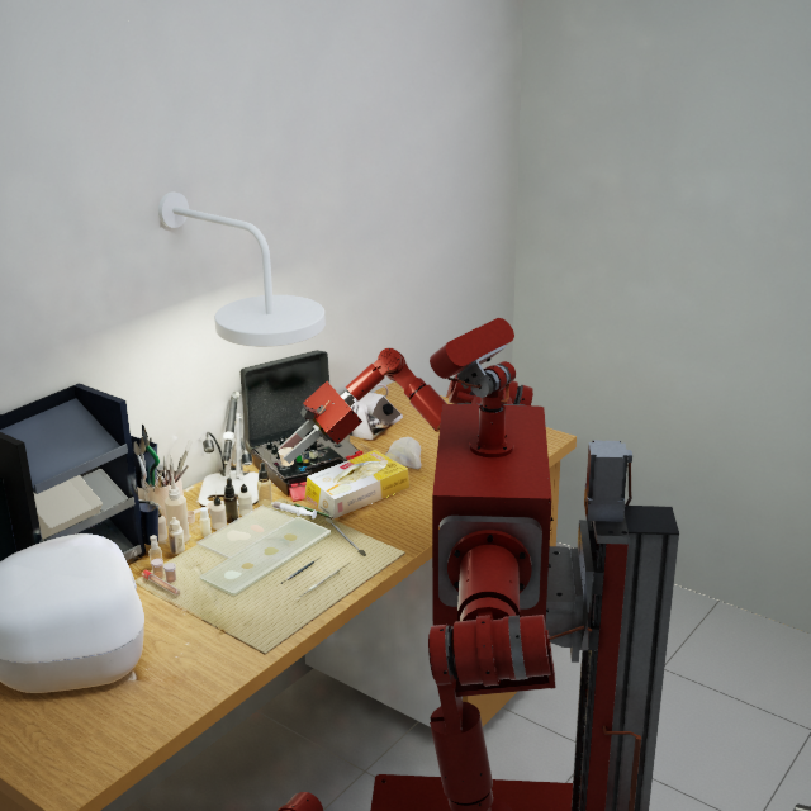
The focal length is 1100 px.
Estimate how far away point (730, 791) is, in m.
2.654
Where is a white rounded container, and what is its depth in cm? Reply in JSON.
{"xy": [57, 621], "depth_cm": 180.1}
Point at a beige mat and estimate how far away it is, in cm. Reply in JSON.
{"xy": [247, 610], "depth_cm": 207.5}
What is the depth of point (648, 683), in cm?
181.5
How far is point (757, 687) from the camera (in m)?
2.994
